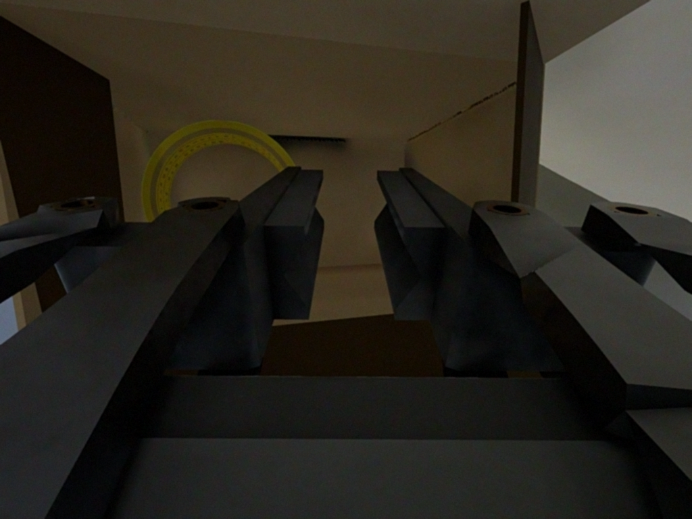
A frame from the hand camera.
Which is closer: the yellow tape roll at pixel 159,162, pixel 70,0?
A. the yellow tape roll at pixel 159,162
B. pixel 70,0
B
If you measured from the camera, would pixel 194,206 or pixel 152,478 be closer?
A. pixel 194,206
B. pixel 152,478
B
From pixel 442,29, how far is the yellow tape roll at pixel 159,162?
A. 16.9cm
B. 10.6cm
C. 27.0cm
A
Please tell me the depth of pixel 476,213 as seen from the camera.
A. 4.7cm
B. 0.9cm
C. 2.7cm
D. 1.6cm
A
